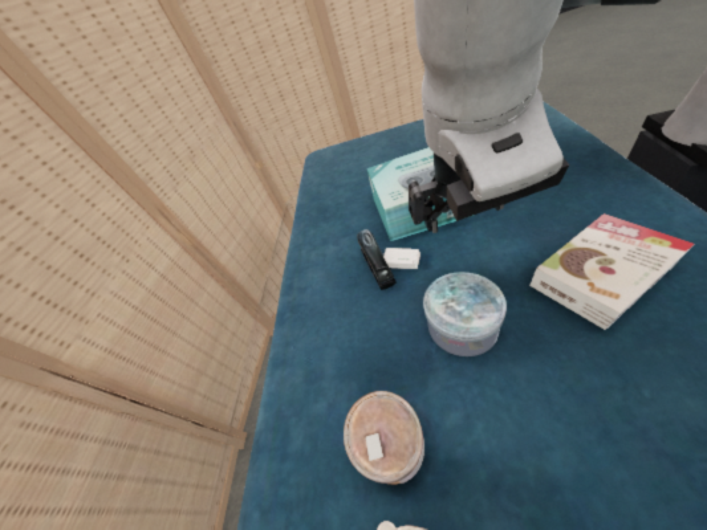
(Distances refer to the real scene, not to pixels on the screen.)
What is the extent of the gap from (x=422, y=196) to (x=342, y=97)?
3.433ft

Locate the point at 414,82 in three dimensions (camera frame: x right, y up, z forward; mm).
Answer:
(257, 780, 1193)

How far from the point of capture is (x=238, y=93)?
1.021 metres

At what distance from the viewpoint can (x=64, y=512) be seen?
0.532 metres

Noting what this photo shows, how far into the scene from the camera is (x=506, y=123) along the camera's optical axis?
0.721 feet

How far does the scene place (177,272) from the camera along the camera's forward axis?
880 mm

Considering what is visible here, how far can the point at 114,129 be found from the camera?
721 millimetres

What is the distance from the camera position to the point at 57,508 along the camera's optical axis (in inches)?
20.61

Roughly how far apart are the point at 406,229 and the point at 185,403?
0.864 m

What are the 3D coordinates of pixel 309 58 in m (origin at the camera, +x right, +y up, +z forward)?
(-0.168, 0.780, 1.040)

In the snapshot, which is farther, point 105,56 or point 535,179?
point 105,56

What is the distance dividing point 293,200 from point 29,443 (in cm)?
114.3

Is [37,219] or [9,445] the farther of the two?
[37,219]

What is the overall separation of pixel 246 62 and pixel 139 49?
0.327 metres

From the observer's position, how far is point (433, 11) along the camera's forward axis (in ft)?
0.545

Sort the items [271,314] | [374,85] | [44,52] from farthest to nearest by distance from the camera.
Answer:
[271,314] → [374,85] → [44,52]

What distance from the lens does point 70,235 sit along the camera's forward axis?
61.4 cm
